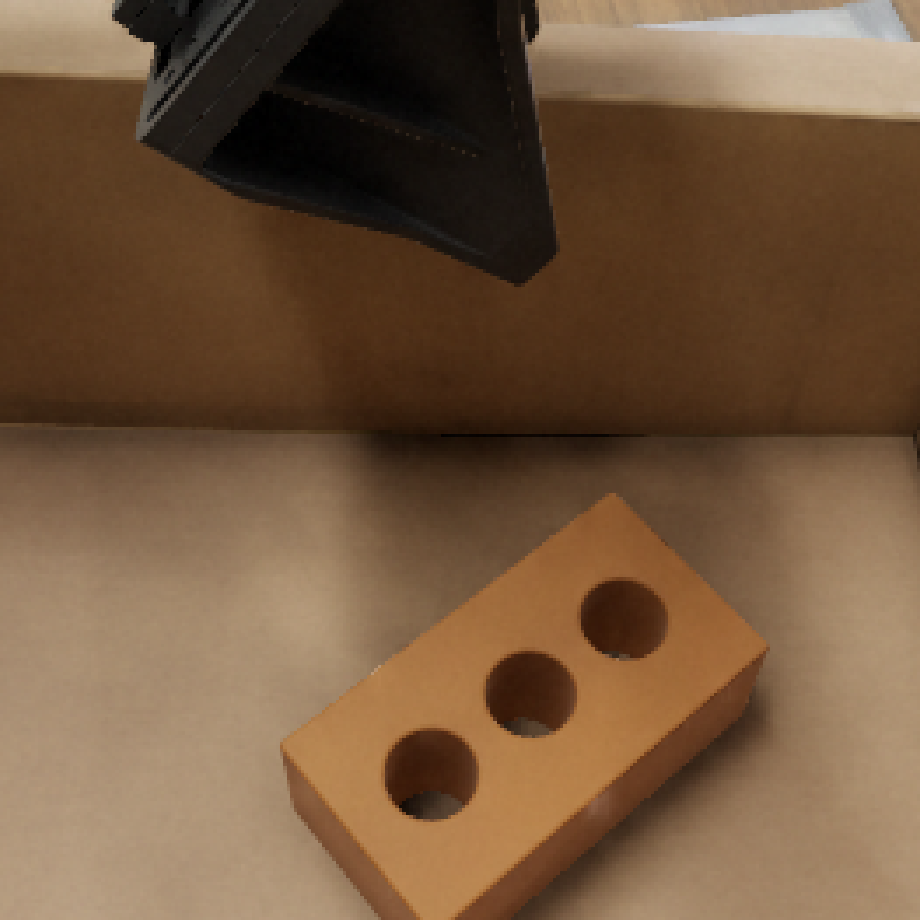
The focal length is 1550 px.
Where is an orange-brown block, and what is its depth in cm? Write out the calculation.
Pixel: (494, 862)
Endpoints: (345, 874), (692, 570)
Size in pixels = √((692 − 345)² + (874 − 570)²) = 461 px
Physical size ≈ 10.3 cm
Depth = focal length × physical size ÷ size in pixels = 1550 × 10.3 ÷ 461 = 34.6 cm
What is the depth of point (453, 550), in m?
0.41
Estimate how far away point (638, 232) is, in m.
0.36
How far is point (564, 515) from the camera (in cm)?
41.5
